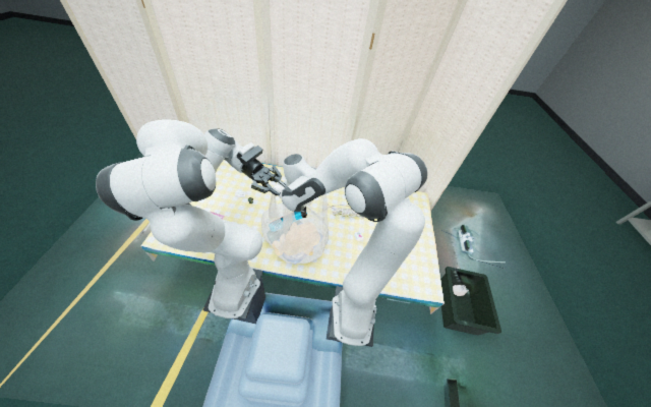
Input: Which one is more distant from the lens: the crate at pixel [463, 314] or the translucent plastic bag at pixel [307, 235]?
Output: the crate
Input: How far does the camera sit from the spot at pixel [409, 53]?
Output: approximately 1194 mm
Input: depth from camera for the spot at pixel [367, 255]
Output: approximately 691 mm
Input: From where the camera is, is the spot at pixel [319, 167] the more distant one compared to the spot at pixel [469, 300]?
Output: no
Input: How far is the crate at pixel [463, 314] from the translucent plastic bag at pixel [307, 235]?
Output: approximately 1449 mm
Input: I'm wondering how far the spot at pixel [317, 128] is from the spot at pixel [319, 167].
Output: approximately 723 mm
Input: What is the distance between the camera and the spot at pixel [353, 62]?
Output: approximately 1089 mm
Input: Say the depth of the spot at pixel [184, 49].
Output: approximately 1174 mm
